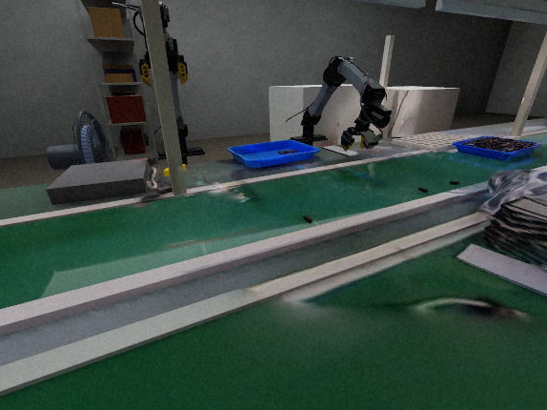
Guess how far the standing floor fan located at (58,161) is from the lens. 119.4 cm
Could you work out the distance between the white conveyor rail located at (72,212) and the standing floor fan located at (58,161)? 63.6 cm
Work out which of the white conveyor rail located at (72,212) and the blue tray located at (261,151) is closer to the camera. the white conveyor rail
